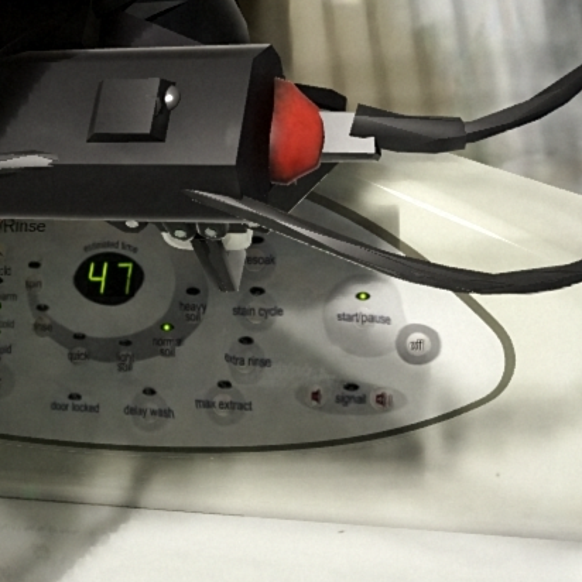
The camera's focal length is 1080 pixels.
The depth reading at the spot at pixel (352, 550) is 45.9 cm.
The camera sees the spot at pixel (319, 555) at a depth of 45.8 cm.
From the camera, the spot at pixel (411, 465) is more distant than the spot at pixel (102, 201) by 20.9 cm.
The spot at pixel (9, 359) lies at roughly 51.0 cm from the camera.
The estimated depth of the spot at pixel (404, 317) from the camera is 46.0 cm.
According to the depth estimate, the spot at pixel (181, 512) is 49.3 cm from the camera.
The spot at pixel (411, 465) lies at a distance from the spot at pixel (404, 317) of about 6.2 cm.
